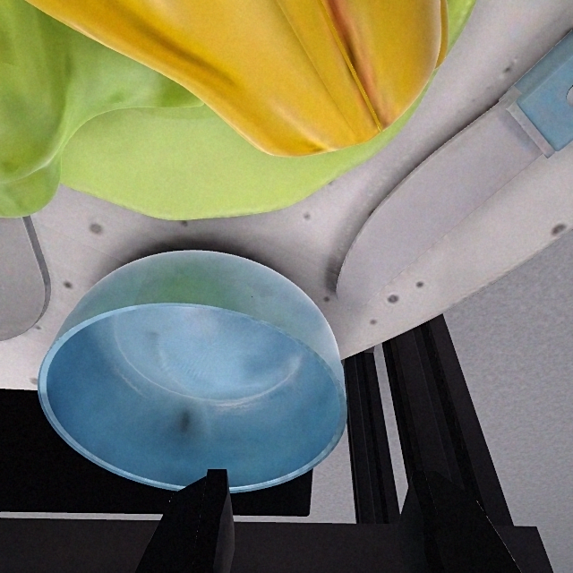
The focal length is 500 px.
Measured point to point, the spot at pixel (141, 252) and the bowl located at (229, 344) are 0.04 m apart.
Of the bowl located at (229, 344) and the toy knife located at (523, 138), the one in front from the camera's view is the toy knife.
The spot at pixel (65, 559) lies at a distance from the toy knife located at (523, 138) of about 0.24 m.
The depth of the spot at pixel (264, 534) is 0.23 m.
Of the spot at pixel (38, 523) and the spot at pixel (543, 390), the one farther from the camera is the spot at pixel (543, 390).
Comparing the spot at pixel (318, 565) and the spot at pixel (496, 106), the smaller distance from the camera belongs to the spot at pixel (496, 106).
